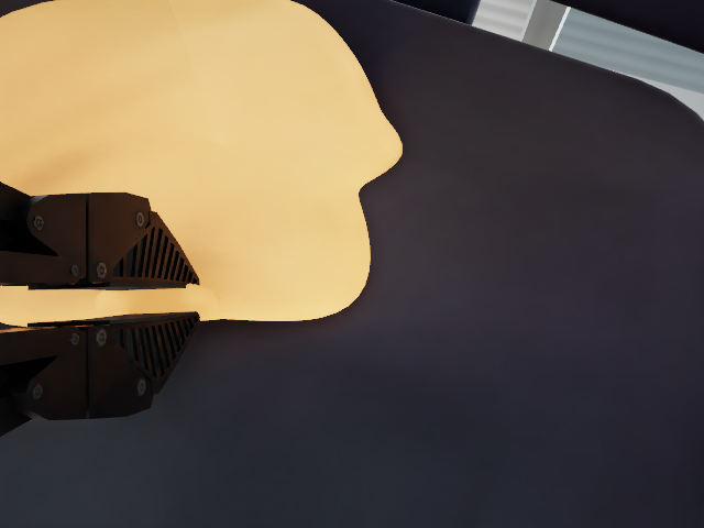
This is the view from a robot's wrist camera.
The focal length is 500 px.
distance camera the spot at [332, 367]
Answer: Roughly 8.1 inches.
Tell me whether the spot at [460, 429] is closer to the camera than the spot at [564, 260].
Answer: Yes.
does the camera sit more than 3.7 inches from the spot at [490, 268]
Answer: Yes.
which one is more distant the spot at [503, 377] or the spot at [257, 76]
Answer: The farther one is the spot at [257, 76].
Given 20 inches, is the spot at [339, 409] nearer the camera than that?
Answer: Yes.
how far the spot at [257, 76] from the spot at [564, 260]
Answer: Just about 7.0 inches.
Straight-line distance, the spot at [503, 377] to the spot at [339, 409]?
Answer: I get 2.7 inches.
